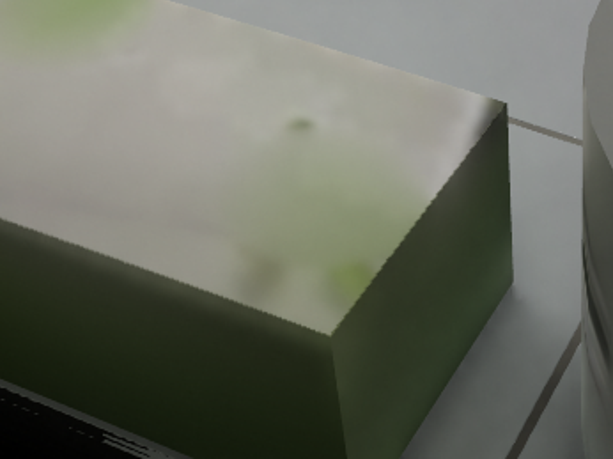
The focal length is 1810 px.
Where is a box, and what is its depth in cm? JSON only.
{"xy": [174, 233], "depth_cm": 52.6}
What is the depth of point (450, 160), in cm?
55.0
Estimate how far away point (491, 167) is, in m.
0.574
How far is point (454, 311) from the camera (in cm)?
57.9
